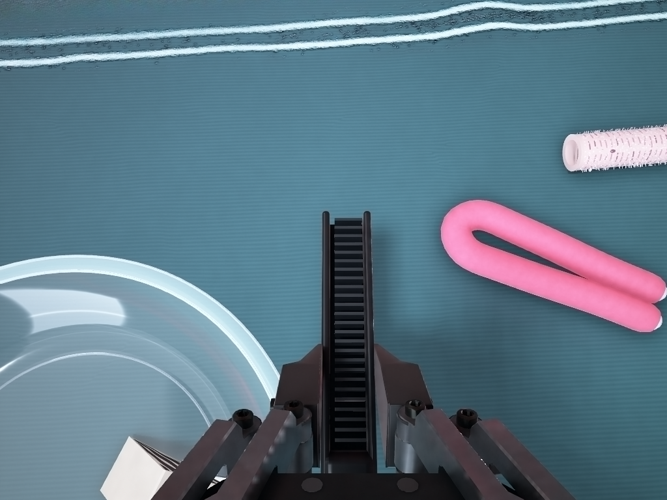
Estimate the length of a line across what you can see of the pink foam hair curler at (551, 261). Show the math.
Actual size ~ 12.1 cm
Endpoints: (442, 223), (660, 300)
Size in pixels = sqrt((660 - 442)**2 + (300 - 223)**2) = 231 px
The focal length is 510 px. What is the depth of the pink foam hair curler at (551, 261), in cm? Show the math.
Distance = focal length * actual size / size in pixels = 510 * 12.1 / 231 = 26.7 cm
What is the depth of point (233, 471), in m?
0.101
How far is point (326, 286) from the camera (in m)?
0.202
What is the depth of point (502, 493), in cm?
9.5
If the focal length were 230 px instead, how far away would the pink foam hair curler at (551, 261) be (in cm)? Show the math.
Distance = focal length * actual size / size in pixels = 230 * 12.1 / 231 = 12.0 cm
